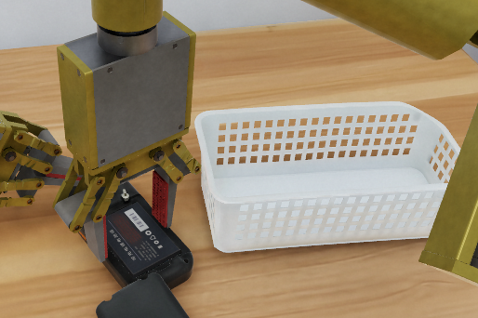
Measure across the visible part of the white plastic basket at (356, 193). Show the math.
True size ~ 14.0 cm
Edges: (324, 104), (335, 243)
Apparent size = sqrt((335 - 324)**2 + (243 - 104)**2) = 139 px
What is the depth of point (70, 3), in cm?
85.2
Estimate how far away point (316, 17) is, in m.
0.956
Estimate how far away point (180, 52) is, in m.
0.458
